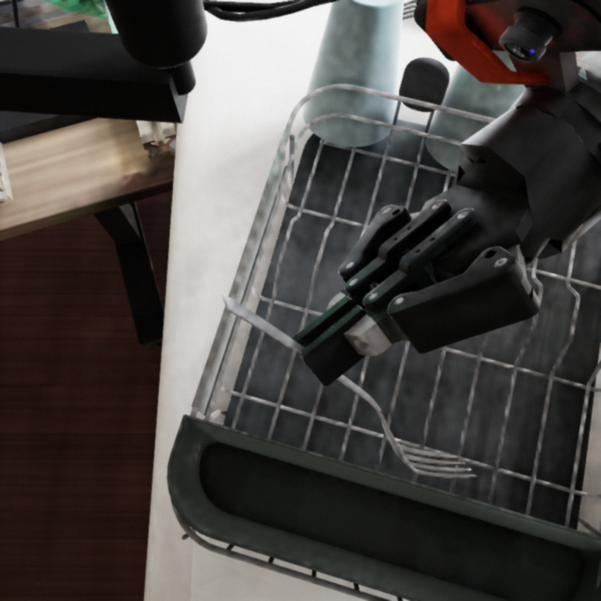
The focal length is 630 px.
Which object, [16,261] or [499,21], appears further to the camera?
[16,261]

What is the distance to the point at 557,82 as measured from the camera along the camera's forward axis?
29.0cm

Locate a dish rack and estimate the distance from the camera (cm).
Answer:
[428, 77], 52.1 cm

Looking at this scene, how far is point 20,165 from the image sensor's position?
73.2cm

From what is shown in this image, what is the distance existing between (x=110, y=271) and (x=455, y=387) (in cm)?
120.6

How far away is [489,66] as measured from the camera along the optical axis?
0.962 ft

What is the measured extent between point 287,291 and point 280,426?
0.122 metres

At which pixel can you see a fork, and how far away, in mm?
(399, 450), 336 mm

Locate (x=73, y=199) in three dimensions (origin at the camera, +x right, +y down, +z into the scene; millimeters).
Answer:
(-260, -115, 718)

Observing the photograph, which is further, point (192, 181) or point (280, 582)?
point (192, 181)

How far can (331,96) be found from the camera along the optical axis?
1.810 ft

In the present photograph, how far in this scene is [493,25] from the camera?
0.285m

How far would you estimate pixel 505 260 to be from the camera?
10.12 inches

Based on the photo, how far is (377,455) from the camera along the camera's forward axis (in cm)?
53.0

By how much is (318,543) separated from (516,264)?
0.997 ft

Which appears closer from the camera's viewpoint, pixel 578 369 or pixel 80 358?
pixel 578 369

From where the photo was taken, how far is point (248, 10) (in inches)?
14.77

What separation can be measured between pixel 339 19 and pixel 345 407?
12.70 inches

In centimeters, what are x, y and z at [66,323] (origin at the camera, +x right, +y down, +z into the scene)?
(-57.5, 5.7, 153.6)
